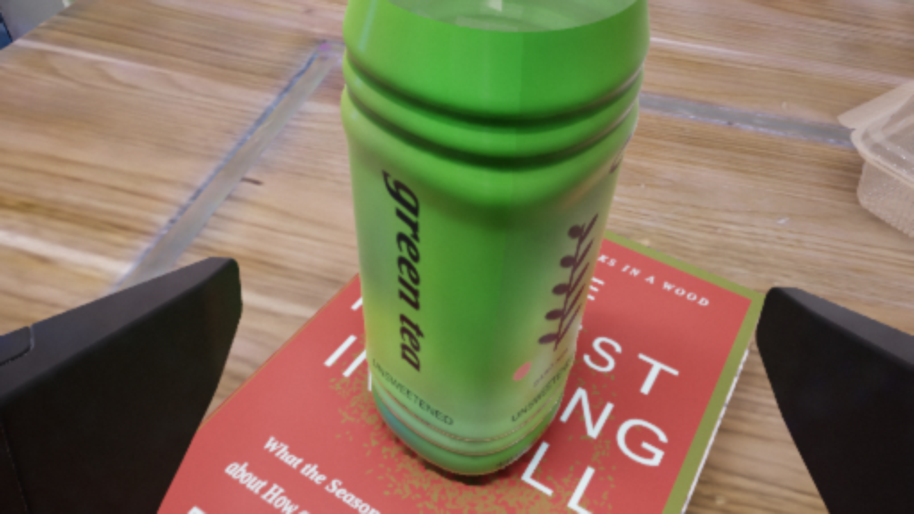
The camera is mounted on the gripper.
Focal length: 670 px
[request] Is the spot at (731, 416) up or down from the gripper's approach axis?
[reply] down
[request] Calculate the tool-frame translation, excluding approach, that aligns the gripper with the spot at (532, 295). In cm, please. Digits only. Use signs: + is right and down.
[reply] [1.0, 2.3]
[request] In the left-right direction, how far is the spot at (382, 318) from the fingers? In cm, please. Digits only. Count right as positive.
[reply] -2.9
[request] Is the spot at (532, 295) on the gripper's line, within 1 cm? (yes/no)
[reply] No.
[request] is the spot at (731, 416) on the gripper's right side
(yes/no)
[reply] Yes.
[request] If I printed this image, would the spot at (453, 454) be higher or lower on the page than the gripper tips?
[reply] Lower.
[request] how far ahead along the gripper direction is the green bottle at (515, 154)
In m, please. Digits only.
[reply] 0.027
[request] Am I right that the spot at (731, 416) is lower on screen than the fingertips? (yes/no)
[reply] Yes.
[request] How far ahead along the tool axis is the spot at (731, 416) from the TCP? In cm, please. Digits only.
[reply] 14.3
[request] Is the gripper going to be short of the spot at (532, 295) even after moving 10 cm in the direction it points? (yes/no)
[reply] No.
